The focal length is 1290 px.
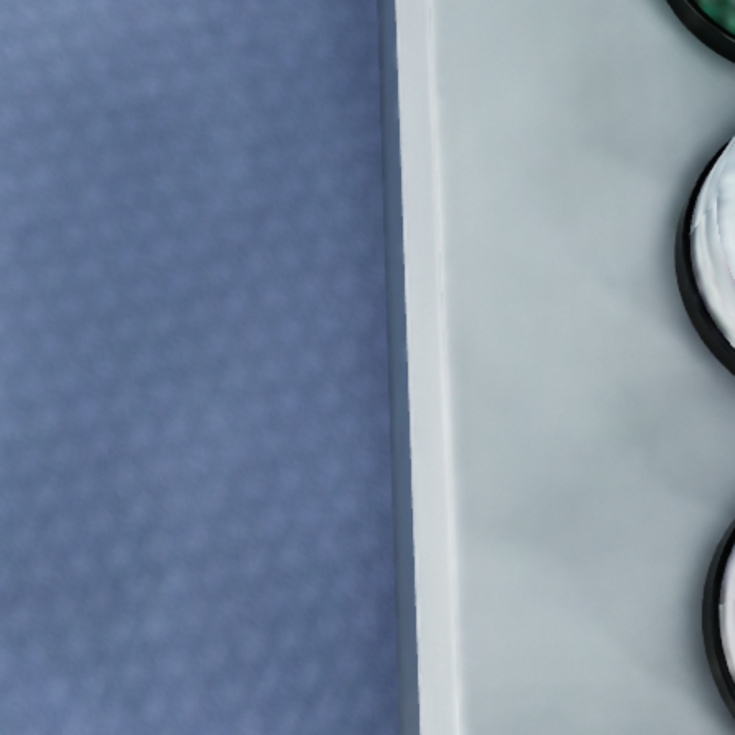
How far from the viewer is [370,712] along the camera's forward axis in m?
0.174

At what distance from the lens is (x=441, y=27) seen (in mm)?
128

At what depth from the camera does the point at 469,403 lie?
11.7cm

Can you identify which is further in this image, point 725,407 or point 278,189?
point 278,189

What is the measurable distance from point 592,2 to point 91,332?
91mm

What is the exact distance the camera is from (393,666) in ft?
0.576

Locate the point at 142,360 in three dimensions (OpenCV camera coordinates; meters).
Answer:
(-0.033, -0.001, 0.187)

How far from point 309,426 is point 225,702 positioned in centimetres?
4.1

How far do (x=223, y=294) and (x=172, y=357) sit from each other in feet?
0.040

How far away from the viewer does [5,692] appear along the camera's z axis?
0.172 metres

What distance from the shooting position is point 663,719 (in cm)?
11.0

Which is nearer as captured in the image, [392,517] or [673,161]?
[673,161]

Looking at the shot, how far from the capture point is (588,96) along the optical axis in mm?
126

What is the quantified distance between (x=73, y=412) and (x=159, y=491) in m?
0.017

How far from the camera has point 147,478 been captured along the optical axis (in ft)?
0.596

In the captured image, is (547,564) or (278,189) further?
(278,189)

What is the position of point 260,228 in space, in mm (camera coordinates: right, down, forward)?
(-16, -21, 193)

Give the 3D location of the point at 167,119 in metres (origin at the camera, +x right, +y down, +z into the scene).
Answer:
(-0.030, -0.038, 0.198)

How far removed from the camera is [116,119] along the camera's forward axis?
198mm

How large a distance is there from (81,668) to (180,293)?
56mm
